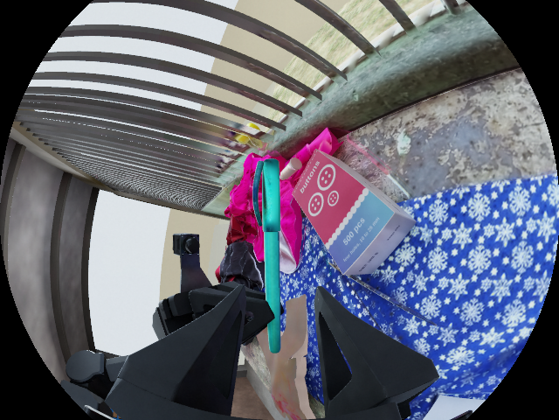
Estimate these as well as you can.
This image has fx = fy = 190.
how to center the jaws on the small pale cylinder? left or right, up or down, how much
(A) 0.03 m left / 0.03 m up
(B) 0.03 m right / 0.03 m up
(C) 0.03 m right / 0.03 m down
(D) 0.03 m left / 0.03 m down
(B)
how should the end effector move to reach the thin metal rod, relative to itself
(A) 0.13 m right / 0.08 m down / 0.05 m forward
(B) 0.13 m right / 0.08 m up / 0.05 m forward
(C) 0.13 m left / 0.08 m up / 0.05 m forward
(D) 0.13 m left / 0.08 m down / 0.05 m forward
(A)
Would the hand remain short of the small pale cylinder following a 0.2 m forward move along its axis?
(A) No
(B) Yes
(B)
